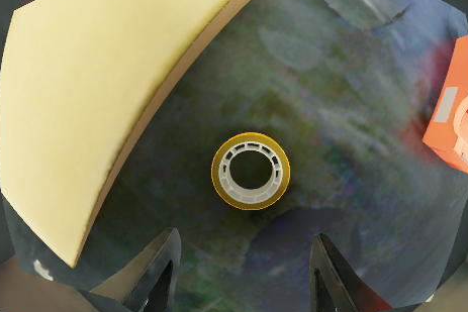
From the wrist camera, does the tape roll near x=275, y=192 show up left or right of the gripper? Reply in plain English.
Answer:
That's right.
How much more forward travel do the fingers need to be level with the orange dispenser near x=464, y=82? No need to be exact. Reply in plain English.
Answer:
Something like 0.05 m.
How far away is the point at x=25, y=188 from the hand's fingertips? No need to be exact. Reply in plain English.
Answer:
Looks like 0.19 m.
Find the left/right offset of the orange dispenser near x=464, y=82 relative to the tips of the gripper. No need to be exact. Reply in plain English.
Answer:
0.14 m right.
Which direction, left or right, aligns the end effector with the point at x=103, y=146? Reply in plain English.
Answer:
The point at x=103, y=146? left.
